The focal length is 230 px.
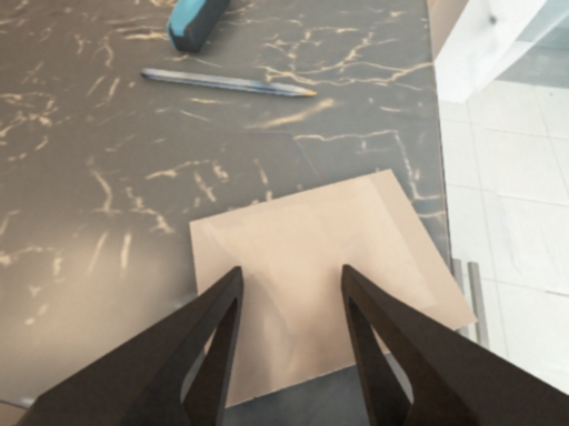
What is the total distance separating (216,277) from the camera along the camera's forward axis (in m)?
0.119

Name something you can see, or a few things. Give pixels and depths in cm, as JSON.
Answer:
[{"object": "grey pen", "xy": [289, 91], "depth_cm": 17.4}]

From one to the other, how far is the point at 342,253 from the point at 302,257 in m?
0.022

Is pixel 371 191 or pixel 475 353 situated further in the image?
pixel 371 191

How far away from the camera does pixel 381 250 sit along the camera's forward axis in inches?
4.84

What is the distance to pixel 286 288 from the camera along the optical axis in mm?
116

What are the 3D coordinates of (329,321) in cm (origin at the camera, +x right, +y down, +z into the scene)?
(2.1, 5.2, 10.9)

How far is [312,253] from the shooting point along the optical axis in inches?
4.84

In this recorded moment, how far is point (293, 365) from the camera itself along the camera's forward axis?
10.2 cm

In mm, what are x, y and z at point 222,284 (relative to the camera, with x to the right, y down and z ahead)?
(-24, 27, 88)

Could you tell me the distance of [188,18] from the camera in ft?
0.610

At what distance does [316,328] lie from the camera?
0.355 ft

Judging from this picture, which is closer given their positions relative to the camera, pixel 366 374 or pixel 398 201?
pixel 366 374

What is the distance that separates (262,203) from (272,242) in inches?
0.97

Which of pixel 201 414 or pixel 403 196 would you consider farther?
pixel 403 196

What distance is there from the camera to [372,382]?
0.082 meters

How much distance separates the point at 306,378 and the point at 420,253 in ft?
0.274

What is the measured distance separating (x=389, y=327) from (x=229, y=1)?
0.304 metres
